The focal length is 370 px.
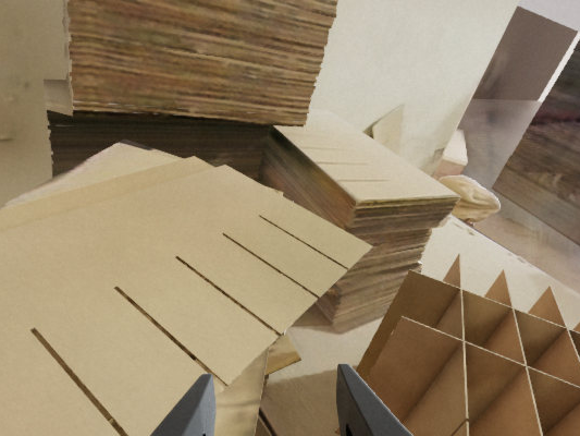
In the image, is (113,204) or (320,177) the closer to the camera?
(113,204)

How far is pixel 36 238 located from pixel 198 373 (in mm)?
162

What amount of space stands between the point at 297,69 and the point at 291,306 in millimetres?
415

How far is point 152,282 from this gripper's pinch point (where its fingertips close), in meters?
0.174

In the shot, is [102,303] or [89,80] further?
[89,80]

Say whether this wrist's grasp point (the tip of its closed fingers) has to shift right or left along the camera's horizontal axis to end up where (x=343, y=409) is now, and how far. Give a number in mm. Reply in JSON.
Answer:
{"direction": "right", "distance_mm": 18}

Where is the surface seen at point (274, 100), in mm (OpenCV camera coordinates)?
(-24, -182, 582)

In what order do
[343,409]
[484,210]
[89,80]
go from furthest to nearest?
[484,210]
[89,80]
[343,409]

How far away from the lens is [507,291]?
0.426 meters

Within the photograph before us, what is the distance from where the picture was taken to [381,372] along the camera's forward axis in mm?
380

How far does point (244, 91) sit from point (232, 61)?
0.152ft

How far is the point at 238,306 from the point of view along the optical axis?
258mm

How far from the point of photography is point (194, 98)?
52.1 centimetres

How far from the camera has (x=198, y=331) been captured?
9.11 inches

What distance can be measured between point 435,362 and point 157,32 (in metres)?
0.478

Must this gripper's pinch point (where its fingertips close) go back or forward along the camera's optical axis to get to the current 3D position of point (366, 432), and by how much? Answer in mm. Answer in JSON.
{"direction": "back", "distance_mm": 33}

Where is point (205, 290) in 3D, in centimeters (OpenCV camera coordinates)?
(-6.1, 5.2, 26.3)

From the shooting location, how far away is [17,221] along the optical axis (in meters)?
0.275

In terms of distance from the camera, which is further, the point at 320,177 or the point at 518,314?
the point at 320,177

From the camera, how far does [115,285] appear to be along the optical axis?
0.246 m

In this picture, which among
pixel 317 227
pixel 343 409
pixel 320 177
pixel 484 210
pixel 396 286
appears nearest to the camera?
pixel 343 409

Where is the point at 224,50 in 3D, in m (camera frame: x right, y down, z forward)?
(-0.089, -0.226, 0.501)

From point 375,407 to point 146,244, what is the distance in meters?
0.246

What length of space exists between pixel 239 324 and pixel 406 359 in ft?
0.647

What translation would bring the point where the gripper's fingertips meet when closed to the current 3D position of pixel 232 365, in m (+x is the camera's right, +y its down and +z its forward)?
(-0.030, 0.038, 0.110)

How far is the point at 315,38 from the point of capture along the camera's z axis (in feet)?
1.812

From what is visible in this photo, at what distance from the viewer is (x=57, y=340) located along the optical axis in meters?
0.201
